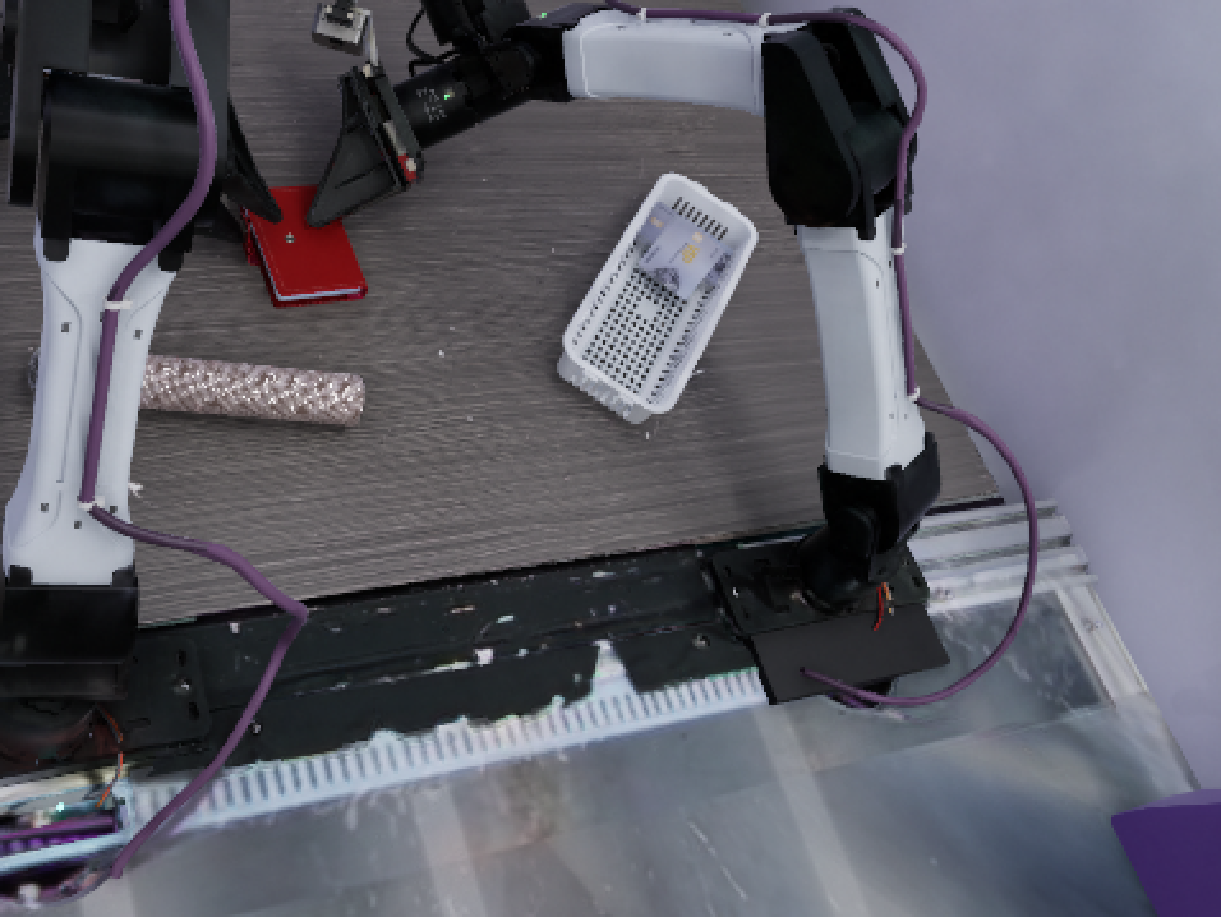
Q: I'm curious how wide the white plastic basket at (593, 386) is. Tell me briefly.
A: Best guess: 11.0 cm.
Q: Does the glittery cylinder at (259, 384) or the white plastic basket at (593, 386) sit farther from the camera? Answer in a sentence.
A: The white plastic basket is further away.
